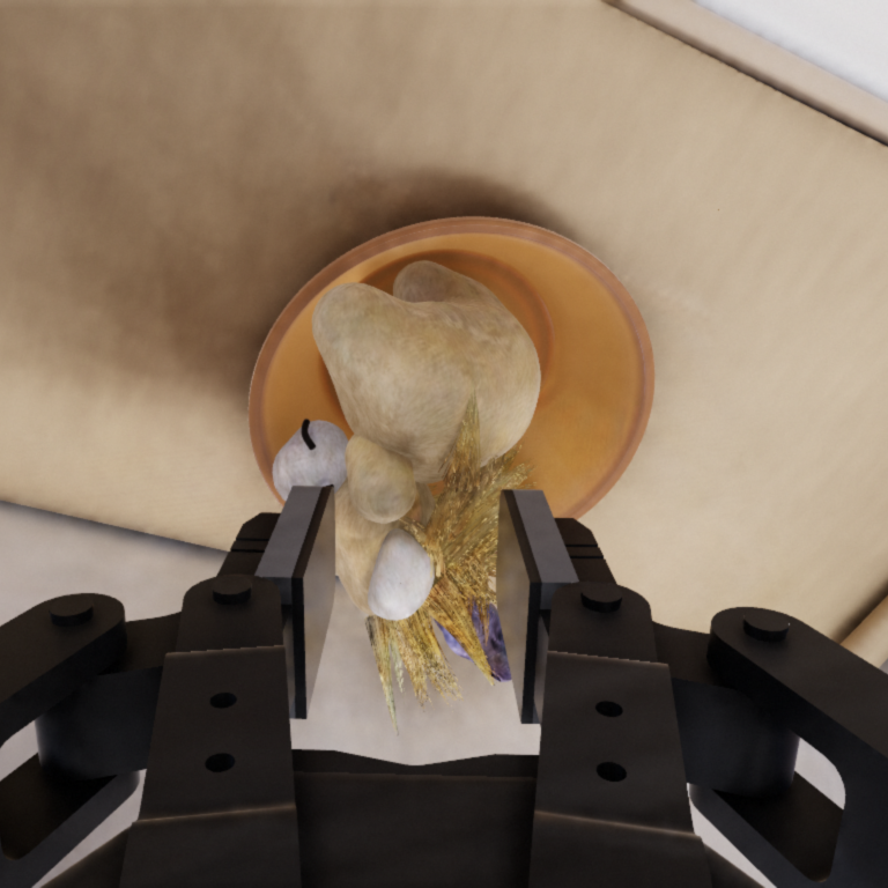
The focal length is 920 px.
What is the separation between the fingertips and the stuffed toy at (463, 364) in centimetres? Just the number.
3.3
Tell me the along-axis distance from the gripper's tips to the spot at (342, 476). Use centimetres. Just the number.
2.5
Please say distance from gripper finger tip until the spot at (397, 128). Use centimetres. Just the number.
8.1
How far are the gripper fingertips from the spot at (1, 15) in centimetres? Just the number.
11.6
sideways + vertical offset from gripper axis to the spot at (342, 476)
Use centimetres.
1.4 left and 0.4 up
